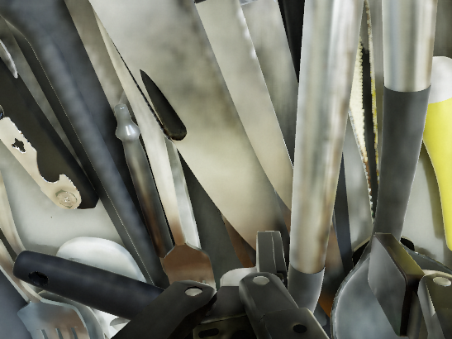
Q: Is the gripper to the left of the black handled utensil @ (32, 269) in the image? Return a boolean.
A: false
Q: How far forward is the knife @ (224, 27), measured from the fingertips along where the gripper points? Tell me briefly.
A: 0.028 m or so.
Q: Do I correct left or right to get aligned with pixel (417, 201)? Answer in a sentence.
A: I'm going with right.
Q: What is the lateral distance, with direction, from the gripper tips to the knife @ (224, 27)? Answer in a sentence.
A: That's 0.038 m left.
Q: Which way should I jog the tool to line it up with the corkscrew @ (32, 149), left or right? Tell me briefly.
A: Left.
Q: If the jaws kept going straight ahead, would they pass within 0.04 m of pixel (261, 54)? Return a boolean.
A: false
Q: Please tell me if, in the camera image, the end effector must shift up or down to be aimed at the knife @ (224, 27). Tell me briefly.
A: Up, as the camera sees it.
